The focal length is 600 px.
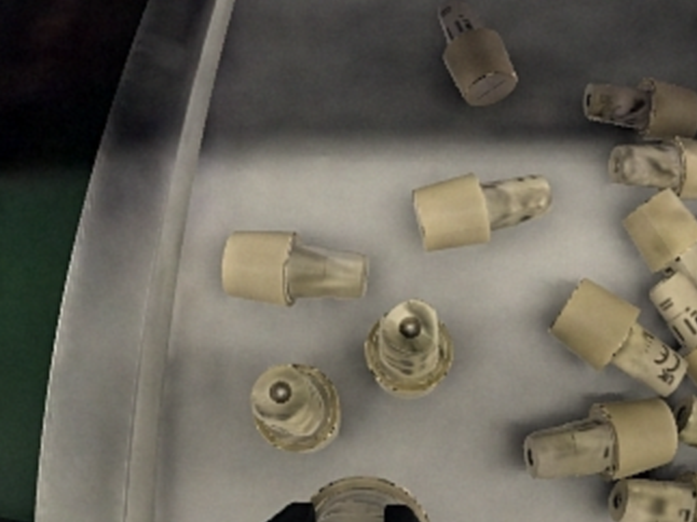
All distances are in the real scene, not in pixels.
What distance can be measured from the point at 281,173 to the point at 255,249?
4.1cm

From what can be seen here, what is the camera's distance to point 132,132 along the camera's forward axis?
7.42 inches

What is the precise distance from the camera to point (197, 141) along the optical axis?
202 millimetres

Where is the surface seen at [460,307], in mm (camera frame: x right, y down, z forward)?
(33, 14, 175)

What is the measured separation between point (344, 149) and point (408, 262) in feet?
0.150

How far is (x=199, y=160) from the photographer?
202 millimetres

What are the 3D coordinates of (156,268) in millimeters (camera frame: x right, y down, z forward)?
(-56, 2, 170)

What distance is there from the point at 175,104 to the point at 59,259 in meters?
0.080

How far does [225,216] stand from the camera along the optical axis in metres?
0.193

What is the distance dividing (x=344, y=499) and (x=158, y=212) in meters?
0.116

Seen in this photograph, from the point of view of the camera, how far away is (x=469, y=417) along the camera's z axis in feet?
0.535

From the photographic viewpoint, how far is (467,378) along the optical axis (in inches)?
6.58

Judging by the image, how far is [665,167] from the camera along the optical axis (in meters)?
0.169

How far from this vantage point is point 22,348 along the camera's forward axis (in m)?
0.205

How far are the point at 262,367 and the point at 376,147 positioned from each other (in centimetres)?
8.1

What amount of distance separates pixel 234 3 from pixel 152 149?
3.38 inches

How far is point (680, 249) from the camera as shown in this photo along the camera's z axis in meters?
0.155

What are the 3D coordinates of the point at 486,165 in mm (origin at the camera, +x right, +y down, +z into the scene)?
(45, -32, 193)
